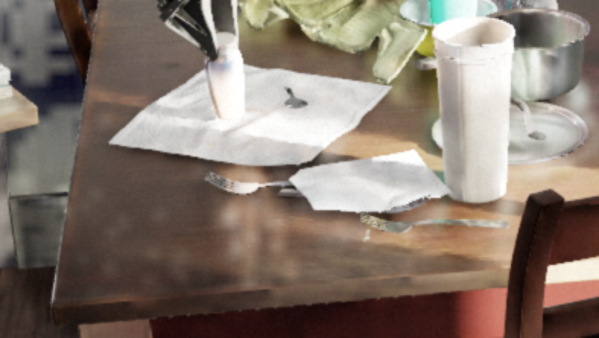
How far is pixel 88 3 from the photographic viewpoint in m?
2.922

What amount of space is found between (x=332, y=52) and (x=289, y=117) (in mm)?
246

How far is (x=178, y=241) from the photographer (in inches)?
71.34

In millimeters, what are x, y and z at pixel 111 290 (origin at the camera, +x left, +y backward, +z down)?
(197, -1722, 127)

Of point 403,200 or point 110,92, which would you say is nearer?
point 403,200

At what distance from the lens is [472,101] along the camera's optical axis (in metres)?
1.789

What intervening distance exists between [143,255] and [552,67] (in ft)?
2.025

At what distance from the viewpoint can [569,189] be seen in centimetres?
187.0

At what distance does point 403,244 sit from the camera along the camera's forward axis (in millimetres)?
1773

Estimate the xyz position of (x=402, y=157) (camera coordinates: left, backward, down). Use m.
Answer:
(-0.125, -1.969, -0.014)

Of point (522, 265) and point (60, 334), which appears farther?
point (60, 334)

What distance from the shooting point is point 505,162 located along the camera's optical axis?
1.846 m

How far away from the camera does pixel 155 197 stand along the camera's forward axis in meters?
1.916

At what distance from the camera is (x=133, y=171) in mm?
1985

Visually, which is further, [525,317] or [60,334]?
[60,334]

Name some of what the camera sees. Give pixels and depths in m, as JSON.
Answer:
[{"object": "green cloth", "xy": [350, 8], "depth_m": 2.363}, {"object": "white napkin", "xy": [406, 184], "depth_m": 1.891}, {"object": "white paper towel", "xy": [256, 145], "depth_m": 2.016}, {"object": "tall white tumbler", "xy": [472, 96], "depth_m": 1.786}]

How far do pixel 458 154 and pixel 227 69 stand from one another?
1.159ft

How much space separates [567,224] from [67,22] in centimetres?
125.7
